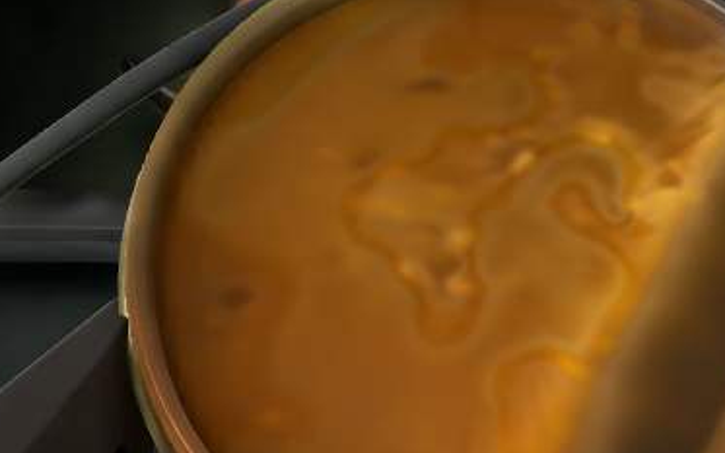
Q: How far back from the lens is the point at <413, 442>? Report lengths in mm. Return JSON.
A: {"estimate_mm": 101}
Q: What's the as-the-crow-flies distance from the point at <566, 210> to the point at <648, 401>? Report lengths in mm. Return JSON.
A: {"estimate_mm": 20}
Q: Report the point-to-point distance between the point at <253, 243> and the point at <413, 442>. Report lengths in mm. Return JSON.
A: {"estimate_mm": 25}
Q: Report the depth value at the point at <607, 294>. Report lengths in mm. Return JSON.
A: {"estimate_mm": 107}
